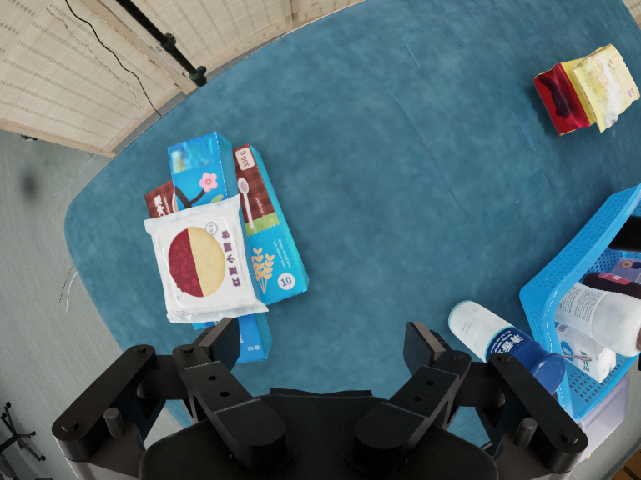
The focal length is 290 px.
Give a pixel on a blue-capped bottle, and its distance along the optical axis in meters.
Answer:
(476, 327), 0.275 meters

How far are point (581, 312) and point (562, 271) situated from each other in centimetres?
5.9

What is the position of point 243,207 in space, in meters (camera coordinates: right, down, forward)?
(-0.077, -0.033, 0.284)

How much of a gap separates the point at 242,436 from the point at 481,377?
84 mm

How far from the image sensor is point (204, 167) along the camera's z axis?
23.7 cm

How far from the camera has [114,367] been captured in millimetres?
75

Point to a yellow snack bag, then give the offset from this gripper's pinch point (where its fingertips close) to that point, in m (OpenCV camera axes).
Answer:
(601, 72), offset (0.358, -0.264, 0.056)

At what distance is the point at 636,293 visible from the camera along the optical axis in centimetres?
22.1

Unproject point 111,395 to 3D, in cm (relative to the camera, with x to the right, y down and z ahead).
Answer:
(-6.0, 4.5, 6.1)

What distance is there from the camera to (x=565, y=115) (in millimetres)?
272

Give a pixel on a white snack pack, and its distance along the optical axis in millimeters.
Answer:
(193, 250), 210 millimeters

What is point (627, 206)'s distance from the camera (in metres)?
0.227

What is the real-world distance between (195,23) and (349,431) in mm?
1020

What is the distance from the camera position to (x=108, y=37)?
50.7cm

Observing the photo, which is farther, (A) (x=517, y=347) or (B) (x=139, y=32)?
(B) (x=139, y=32)

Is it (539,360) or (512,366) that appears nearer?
(512,366)

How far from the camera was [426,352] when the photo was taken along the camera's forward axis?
108 millimetres

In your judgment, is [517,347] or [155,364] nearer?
[155,364]

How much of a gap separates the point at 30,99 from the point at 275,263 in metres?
0.899

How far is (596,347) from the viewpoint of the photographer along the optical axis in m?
0.249
